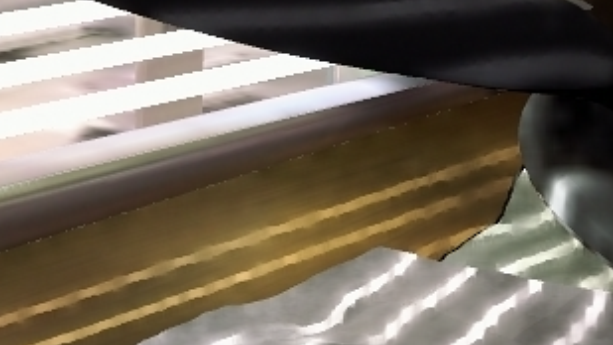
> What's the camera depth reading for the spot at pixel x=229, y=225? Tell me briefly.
69.9 cm or so.
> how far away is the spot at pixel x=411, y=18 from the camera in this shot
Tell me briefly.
Approximately 33.7 cm.
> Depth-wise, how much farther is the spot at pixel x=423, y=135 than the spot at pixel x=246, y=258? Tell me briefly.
Approximately 14.8 cm.
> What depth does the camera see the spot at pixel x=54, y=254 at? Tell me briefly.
Roughly 66.4 cm.
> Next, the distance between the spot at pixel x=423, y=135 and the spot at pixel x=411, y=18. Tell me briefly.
roughly 47.9 cm
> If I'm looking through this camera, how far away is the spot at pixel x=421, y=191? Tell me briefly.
About 74.3 cm.
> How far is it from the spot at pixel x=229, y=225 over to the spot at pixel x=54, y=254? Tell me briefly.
Close to 7.6 cm.
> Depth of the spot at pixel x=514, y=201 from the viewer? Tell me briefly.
71.2 cm or so.
